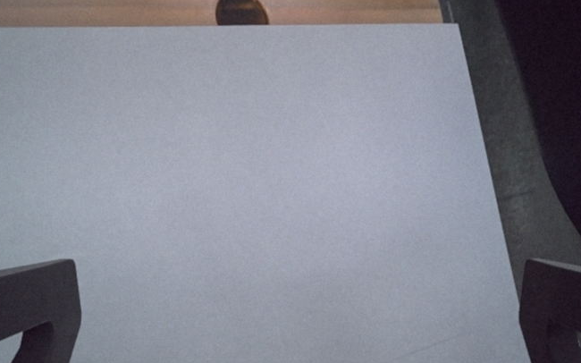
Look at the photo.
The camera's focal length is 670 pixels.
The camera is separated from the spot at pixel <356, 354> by 22.5 inches.
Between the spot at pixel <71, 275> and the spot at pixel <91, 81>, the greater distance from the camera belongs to the spot at pixel <91, 81>.
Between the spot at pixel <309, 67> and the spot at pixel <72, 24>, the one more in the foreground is the spot at pixel <72, 24>.
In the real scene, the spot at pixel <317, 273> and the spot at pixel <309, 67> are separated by 7.1 inches, point to point.
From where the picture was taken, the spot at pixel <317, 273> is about 22.2 inches away.
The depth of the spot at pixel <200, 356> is 19.6 inches.
